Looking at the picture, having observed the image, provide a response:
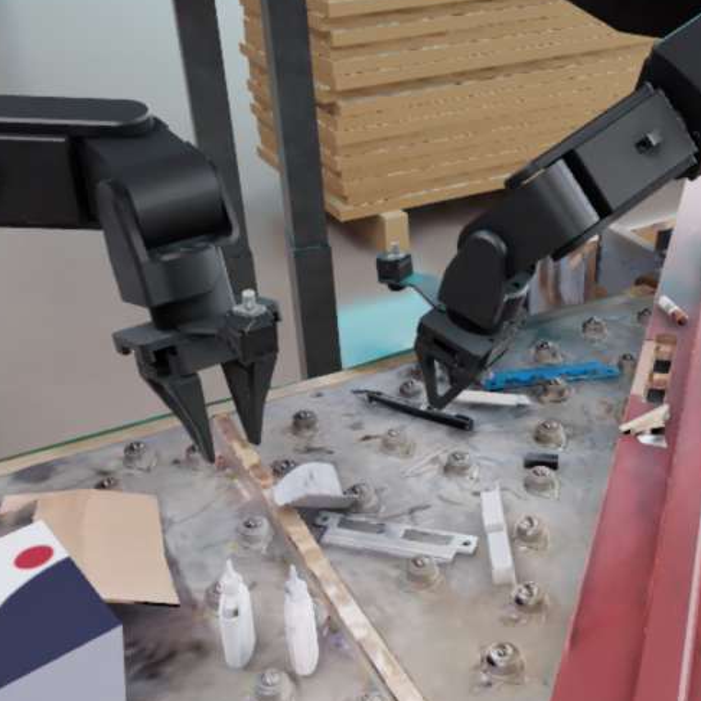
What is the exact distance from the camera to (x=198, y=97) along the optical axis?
3.741 feet

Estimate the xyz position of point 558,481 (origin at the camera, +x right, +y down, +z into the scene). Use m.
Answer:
(0.190, 0.119, 0.896)

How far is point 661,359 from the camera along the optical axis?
1078 millimetres

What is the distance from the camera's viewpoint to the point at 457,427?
0.976 meters

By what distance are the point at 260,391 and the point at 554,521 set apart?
29.3cm

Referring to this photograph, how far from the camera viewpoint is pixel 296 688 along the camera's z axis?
70.1 centimetres

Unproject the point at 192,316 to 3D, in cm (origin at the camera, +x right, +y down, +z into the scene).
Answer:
(-10.2, -2.0, 68.5)

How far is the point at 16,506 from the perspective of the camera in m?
0.854

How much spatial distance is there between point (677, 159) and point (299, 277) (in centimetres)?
53.9

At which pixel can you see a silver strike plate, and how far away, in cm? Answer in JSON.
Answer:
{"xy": [338, 535], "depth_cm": 84.3}

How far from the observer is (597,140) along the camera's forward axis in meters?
0.817

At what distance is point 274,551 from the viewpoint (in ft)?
2.756

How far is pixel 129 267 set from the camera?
675 mm
